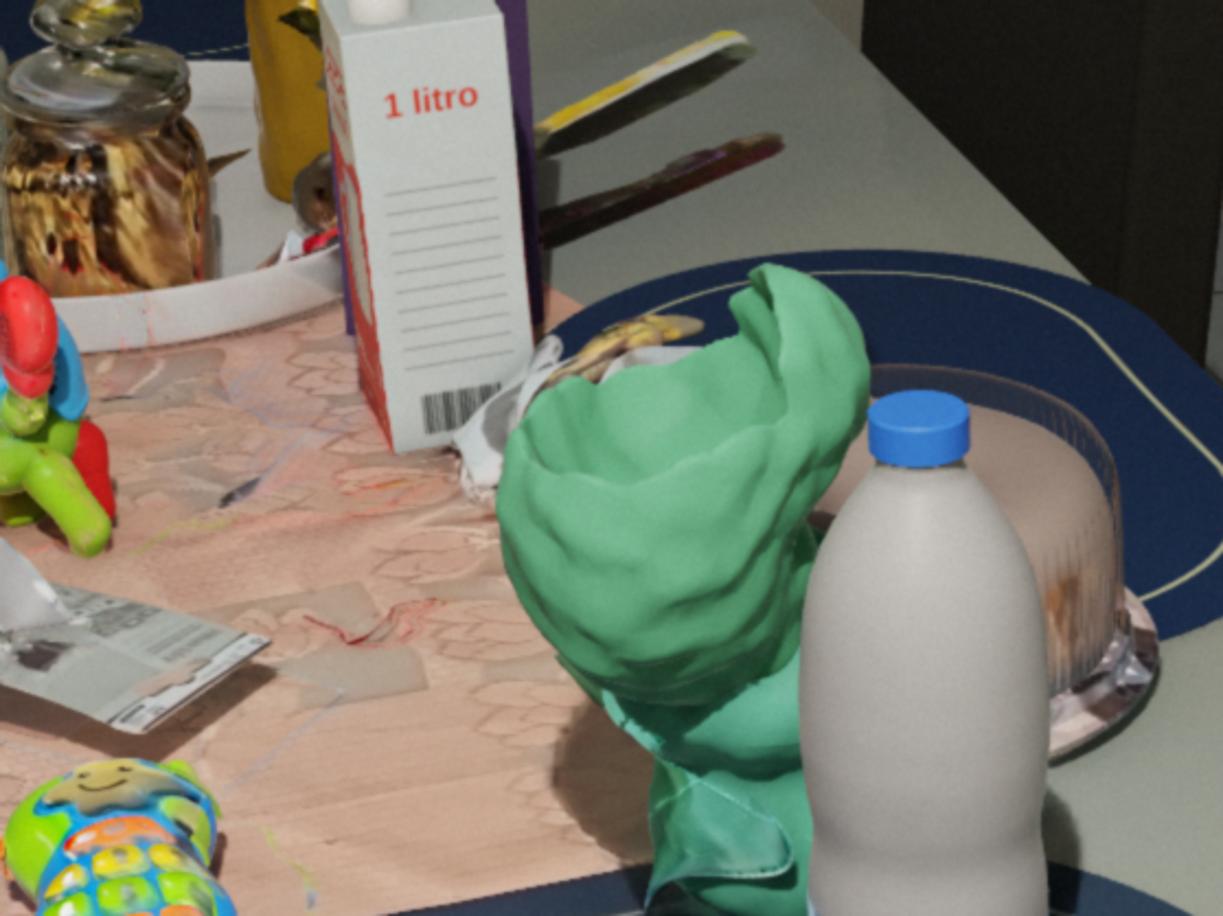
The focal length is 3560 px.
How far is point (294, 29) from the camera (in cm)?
179.0
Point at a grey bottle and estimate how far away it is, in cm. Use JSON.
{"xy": [888, 608], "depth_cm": 103.5}
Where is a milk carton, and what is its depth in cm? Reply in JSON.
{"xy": [461, 329], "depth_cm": 154.4}
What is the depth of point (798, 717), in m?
1.128
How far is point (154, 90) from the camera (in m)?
1.654
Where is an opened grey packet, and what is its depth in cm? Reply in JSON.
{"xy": [126, 671], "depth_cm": 132.3}
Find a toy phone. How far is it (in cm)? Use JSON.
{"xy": [110, 827], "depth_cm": 118.9}
